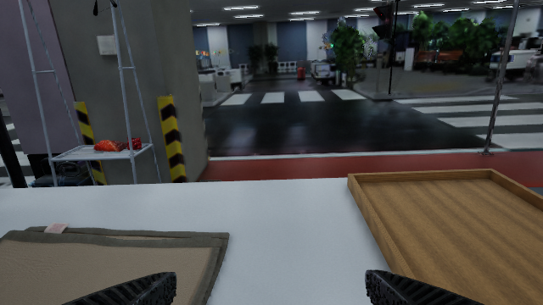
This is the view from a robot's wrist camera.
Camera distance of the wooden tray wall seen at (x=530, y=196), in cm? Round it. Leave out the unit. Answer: 43
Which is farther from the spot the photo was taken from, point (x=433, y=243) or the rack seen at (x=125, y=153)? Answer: rack seen at (x=125, y=153)
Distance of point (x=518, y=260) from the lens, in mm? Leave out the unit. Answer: 325
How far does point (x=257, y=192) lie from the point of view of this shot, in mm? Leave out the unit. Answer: 533
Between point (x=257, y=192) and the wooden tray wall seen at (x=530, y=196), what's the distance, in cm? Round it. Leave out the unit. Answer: 43
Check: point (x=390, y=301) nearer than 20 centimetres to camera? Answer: yes
